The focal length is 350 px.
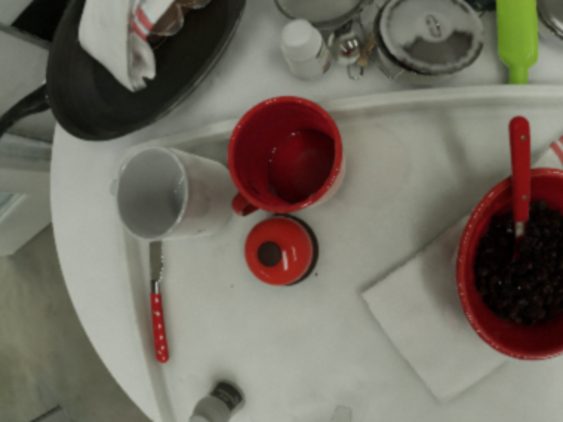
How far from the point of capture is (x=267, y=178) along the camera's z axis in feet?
1.135

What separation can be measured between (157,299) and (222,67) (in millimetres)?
273

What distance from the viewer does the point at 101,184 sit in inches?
16.75

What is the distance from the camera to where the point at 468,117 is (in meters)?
0.296

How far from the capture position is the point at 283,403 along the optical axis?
344 mm

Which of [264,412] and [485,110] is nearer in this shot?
[485,110]

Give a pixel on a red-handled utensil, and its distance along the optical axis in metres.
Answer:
(519,179), 0.220 metres

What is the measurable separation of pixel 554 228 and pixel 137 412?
5.363 feet

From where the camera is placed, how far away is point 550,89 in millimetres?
249

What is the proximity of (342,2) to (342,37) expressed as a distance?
0.199 ft

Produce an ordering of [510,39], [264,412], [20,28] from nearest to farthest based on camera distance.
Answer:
[510,39], [264,412], [20,28]

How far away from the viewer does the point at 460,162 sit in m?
0.299

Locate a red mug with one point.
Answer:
(289,175)

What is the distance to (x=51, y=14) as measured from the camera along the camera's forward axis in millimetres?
575

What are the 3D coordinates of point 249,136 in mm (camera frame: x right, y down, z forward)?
(-28, -63, 295)

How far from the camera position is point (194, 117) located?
38.5 centimetres

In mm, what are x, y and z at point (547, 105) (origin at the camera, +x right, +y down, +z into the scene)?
(258, -114, 268)

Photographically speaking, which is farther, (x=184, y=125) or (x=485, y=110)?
(x=184, y=125)

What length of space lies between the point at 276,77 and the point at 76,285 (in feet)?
1.264
